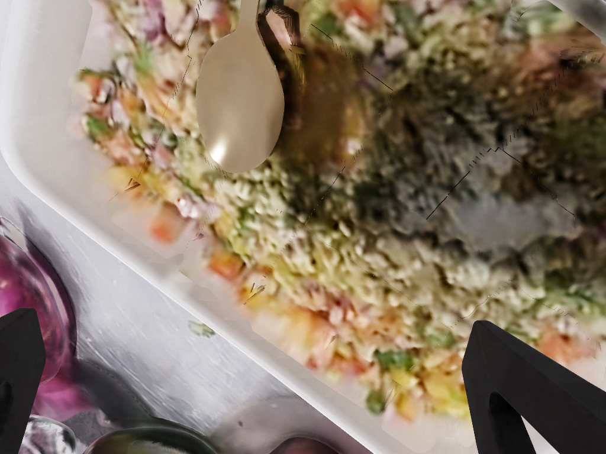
Which one's further back, the spot at <350, 121> or the spot at <187, 172>? Tell me briefly.

The spot at <187, 172> is farther.

Need to know the nearer one: the metal spoon at pixel <244, 83> or the spot at <567, 73>. Tell me briefly.

The spot at <567, 73>, by the look of it.

Please compare the spot at <188, 60> and the spot at <567, 70> and say which is nearer to the camera. Tell me briefly.

The nearer one is the spot at <567, 70>.

i need the depth for the spot at <549, 259>
Report lengths in centimetres. A rough figure will do. Tell me briefly.

I'd estimate 20 cm.

From the camera, how far is the spot at <555, 353>, in centimetres? A rough figure will do. Tell me briefly.

It's about 23 cm away.

